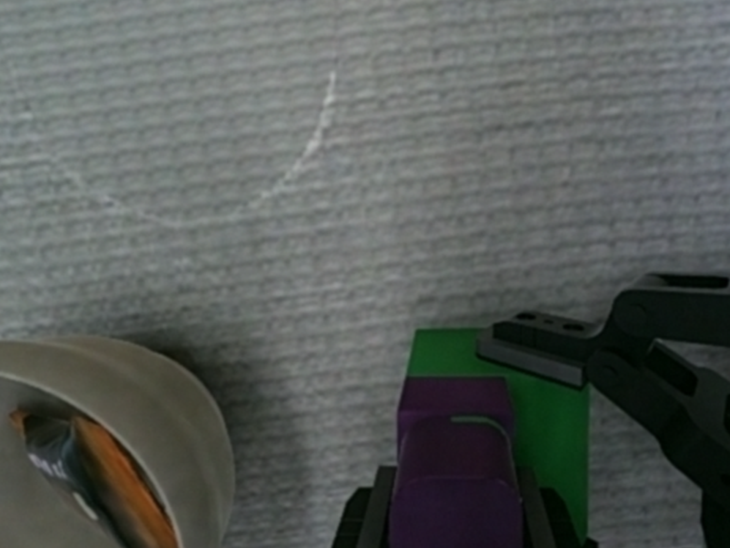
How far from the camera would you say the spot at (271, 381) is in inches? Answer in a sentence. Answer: Seen from the camera, the spot at (271, 381) lies at a depth of 7.2in.
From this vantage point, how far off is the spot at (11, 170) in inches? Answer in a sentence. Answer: Seen from the camera, the spot at (11, 170) lies at a depth of 7.2in.
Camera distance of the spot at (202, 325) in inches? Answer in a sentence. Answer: The spot at (202, 325) lies at roughly 7.2in from the camera.
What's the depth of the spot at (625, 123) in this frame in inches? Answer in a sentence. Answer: Relative to the camera, the spot at (625, 123) sits at a depth of 5.0in.
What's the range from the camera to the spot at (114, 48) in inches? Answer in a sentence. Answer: The distance from the camera to the spot at (114, 48) is 6.4in.
